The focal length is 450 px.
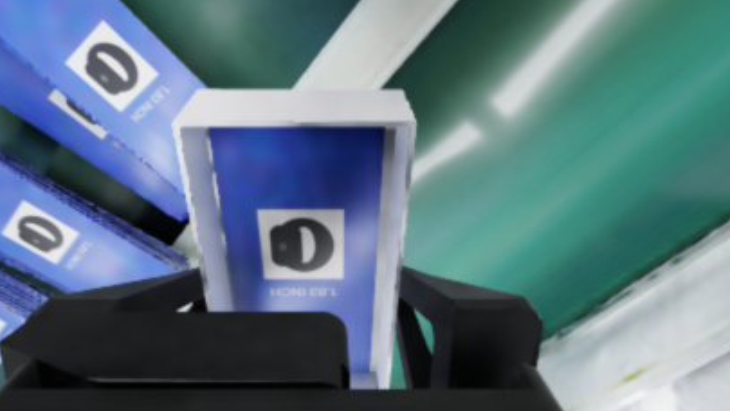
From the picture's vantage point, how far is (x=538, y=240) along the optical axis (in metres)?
0.326

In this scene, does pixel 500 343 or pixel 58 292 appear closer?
pixel 500 343

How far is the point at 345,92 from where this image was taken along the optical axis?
14.6cm

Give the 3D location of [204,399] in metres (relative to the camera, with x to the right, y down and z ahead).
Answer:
(-0.027, 0.033, 0.076)

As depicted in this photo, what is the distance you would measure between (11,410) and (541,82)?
0.269m

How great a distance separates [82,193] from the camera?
28.6 centimetres

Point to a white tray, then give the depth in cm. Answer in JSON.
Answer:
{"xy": [211, 228], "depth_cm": 16.1}

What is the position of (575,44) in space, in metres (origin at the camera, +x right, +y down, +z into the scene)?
(0.114, -0.088, 0.252)

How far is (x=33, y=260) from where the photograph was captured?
0.884 feet

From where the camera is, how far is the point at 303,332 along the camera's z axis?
9.3 centimetres

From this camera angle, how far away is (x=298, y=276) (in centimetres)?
18.7

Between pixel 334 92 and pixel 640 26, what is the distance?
196 millimetres

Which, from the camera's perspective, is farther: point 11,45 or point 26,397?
point 11,45

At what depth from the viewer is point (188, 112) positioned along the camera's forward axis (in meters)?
0.128

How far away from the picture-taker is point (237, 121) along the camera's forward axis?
0.124 meters

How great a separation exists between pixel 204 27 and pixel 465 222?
20.4 centimetres

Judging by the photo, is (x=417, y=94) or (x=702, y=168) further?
(x=702, y=168)
